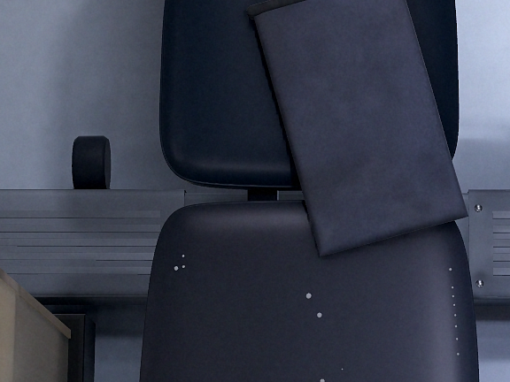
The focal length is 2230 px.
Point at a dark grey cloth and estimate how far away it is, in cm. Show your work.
Pixel: (372, 171)
Opposite edges: (286, 132), (432, 89)
Size in the image = √((432 - 286)² + (132 - 89)²) = 152 px
True size ≈ 11.5 cm
Distance = focal length · true size / size in the image = 2230 · 11.5 / 152 = 168.7 cm
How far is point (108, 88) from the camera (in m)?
2.186
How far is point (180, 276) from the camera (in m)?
1.694
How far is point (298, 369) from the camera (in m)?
1.674
